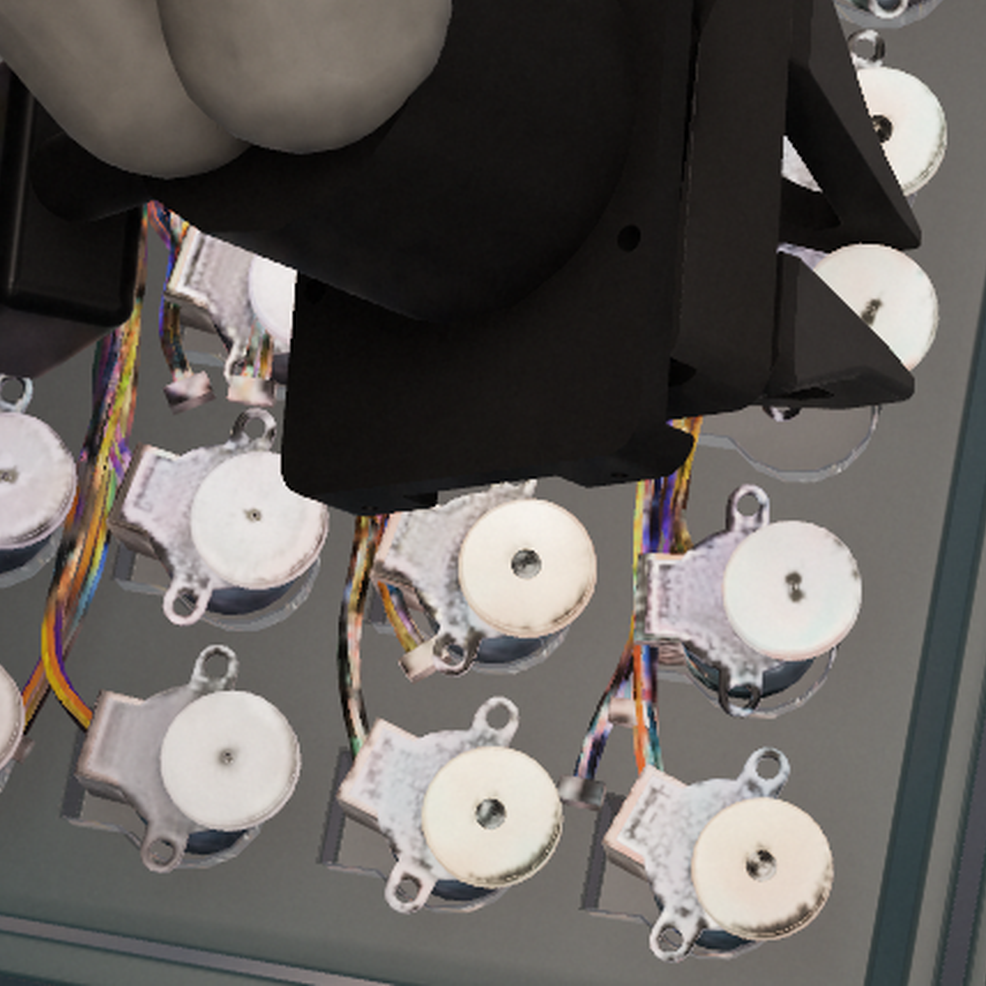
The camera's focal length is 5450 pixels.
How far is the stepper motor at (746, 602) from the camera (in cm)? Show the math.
Physical size ≈ 2.8 cm
Endpoints: (693, 546), (808, 667)
Size in pixels = √((808 − 693)² + (667 − 546)²) = 167 px
Depth = focal length × physical size ÷ size in pixels = 5450 × 2.8 ÷ 167 = 91.4 cm
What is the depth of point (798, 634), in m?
0.857
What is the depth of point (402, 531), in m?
0.877
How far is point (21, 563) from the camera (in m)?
0.900
